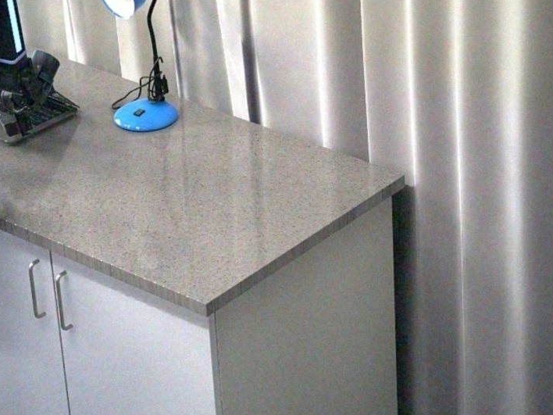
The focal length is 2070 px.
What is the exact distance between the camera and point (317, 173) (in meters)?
4.391

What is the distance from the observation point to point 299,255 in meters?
4.153

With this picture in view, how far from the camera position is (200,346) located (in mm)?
4068

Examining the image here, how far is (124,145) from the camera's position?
4545 mm

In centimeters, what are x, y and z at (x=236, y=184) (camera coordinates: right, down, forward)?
(-8.5, -4.9, 436.7)

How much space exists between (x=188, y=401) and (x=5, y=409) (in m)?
0.636

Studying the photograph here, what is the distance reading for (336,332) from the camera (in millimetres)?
4374

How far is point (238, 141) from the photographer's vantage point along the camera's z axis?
4.533m

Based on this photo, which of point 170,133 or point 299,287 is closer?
point 299,287

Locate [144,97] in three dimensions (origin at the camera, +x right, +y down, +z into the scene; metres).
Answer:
(-0.303, -0.252, 4.749)

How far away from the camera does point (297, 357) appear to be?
4.289 metres

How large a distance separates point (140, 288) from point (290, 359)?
388 millimetres

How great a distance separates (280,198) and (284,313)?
0.832 feet

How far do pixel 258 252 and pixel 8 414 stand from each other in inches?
33.48

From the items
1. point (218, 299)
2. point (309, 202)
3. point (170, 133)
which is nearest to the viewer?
point (218, 299)

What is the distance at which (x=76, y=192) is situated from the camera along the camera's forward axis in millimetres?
4370

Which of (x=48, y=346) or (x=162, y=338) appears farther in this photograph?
(x=48, y=346)

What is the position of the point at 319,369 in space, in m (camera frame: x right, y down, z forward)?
(0.090, 0.340, 4.363)

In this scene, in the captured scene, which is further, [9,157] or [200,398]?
[9,157]

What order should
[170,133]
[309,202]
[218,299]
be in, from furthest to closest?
1. [170,133]
2. [309,202]
3. [218,299]

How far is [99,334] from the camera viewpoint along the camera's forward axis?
4.274 m

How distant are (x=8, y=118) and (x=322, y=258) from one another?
0.783 meters

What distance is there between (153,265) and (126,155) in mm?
478
